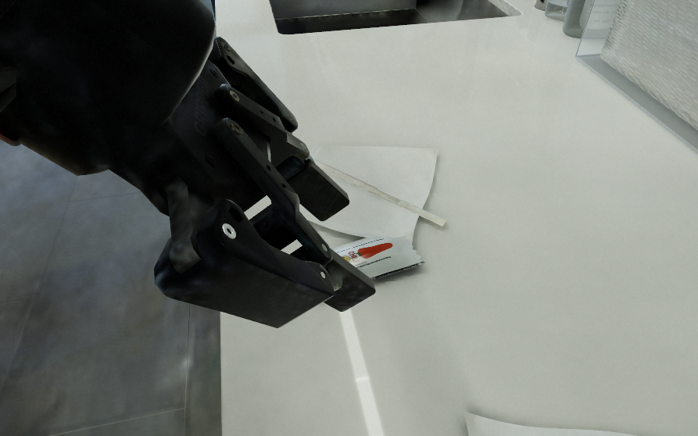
Operator: Any idea how far pixel x=388, y=434 is from the stir stick at pixel x=431, y=216?
Robot: Around 18.2 cm, point to point.
Operator: Any idea how far pixel x=552, y=55 is from pixel x=330, y=32?
Robot: Around 31.9 cm, point to point.
Operator: Any idea how far pixel x=574, y=304 is from pixel x=397, y=243?
Robot: Around 13.3 cm, point to point.
Operator: Any idea how far pixel x=252, y=80 is from pixel x=157, y=101?
Robot: Around 10.1 cm, point to point.
